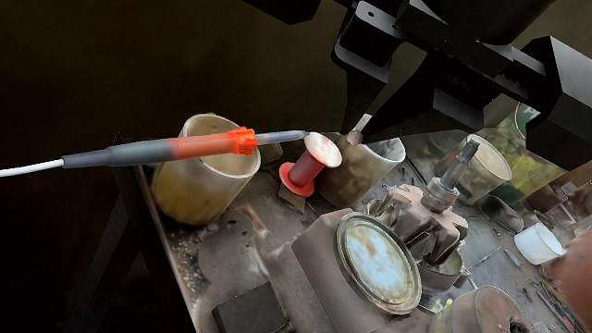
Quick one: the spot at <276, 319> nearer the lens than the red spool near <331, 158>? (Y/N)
Y
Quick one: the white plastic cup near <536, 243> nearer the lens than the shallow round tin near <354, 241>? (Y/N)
N
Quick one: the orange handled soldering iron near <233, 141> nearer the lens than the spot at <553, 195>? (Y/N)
Y
